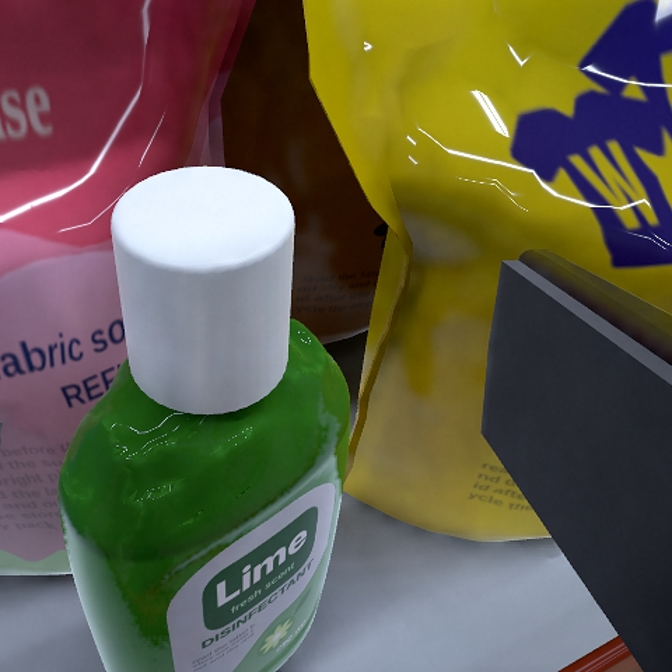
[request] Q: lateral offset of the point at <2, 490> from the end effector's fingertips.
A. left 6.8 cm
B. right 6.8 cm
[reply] A
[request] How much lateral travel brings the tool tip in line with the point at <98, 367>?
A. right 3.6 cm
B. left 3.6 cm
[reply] B
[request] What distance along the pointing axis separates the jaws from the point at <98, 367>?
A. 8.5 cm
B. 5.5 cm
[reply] A
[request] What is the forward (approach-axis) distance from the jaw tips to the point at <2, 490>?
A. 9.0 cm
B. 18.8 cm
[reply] A
